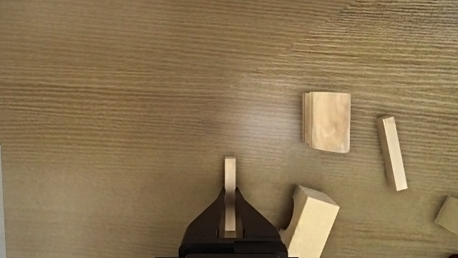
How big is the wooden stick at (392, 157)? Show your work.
Physical size: about 7.1 cm
Endpoints: (384, 116), (399, 190)
Size in the image = sqrt((399 - 384)^2 + (190 - 116)^2) = 76 px
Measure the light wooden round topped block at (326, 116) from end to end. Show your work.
Physical size: about 4.8 cm
Endpoints: (326, 91), (326, 151)
Size in the image = 151 - 91 = 60 px
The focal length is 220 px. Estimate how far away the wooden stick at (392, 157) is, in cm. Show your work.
Depth = focal length * physical size / size in the image = 220 * 7.1 / 76 = 20.6 cm
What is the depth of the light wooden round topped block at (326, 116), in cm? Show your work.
Depth = focal length * physical size / size in the image = 220 * 4.8 / 60 = 17.6 cm
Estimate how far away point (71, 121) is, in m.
0.204
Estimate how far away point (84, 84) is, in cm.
20.1
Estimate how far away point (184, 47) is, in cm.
19.7
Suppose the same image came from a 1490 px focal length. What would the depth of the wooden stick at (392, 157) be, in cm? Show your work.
Depth = focal length * physical size / size in the image = 1490 * 7.1 / 76 = 139.2 cm
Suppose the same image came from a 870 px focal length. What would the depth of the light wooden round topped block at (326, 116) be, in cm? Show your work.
Depth = focal length * physical size / size in the image = 870 * 4.8 / 60 = 69.6 cm
